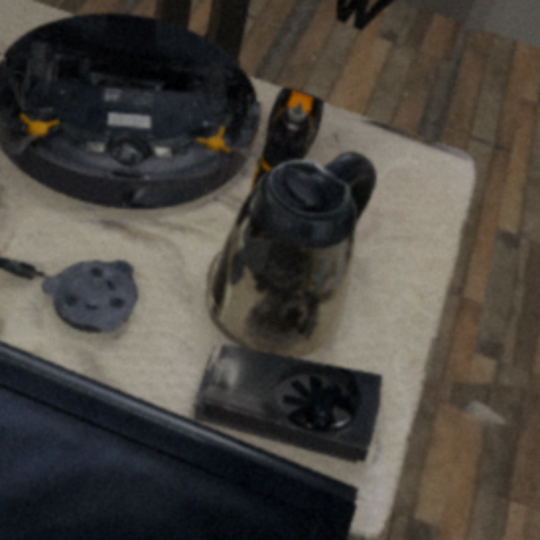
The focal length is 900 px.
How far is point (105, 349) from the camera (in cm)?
93.9
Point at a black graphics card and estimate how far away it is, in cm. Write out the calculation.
Location: (239, 393)
Opposite edges: (203, 378), (375, 421)
Size in pixels = √((375 - 203)² + (421 - 378)²) = 177 px
True size ≈ 18.0 cm
Distance from the camera = focal length · true size / size in pixels = 900 · 18.0 / 177 = 91.5 cm
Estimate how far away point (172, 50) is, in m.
1.19
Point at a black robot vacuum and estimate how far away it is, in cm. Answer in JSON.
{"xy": [115, 105], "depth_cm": 109.8}
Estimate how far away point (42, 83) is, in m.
1.08
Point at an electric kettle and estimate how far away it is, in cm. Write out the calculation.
Location: (286, 215)
Opposite edges: (229, 232), (352, 262)
Size in pixels = √((352 - 229)² + (262 - 232)²) = 127 px
True size ≈ 13.0 cm
Distance from the camera = focal length · true size / size in pixels = 900 · 13.0 / 127 = 92.1 cm
